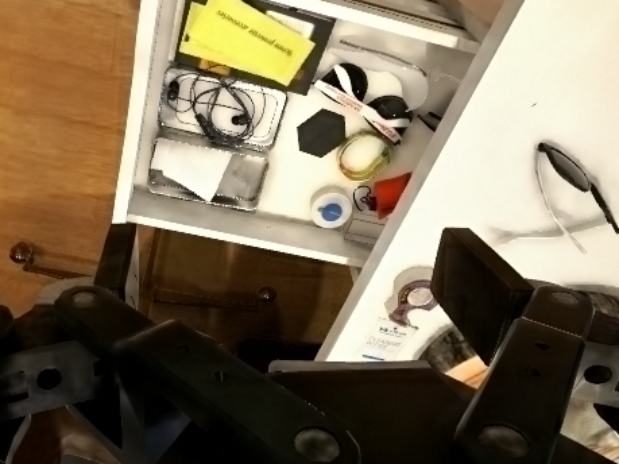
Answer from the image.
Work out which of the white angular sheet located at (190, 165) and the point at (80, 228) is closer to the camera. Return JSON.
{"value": "white angular sheet located at (190, 165)"}
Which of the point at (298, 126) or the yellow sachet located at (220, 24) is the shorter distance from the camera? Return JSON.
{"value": "yellow sachet located at (220, 24)"}
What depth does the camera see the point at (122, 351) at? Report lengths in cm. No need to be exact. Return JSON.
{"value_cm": 9}
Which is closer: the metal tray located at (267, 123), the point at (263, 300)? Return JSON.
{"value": "metal tray located at (267, 123)"}
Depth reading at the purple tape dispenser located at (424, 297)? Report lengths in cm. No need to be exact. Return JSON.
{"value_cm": 71}
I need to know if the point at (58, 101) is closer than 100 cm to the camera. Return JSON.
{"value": false}
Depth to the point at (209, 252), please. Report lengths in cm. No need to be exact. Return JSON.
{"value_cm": 160}
